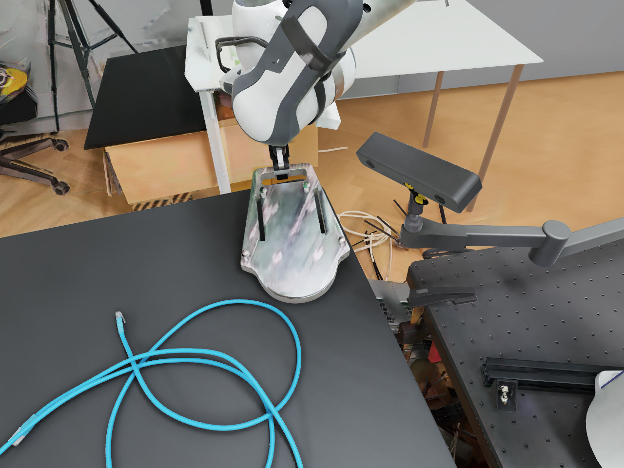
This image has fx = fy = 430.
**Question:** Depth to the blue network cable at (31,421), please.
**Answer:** The blue network cable at (31,421) sits about 57.4 cm away.

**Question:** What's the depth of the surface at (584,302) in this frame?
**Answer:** Roughly 68.9 cm.

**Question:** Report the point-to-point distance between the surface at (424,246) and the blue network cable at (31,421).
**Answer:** ~58.2 cm

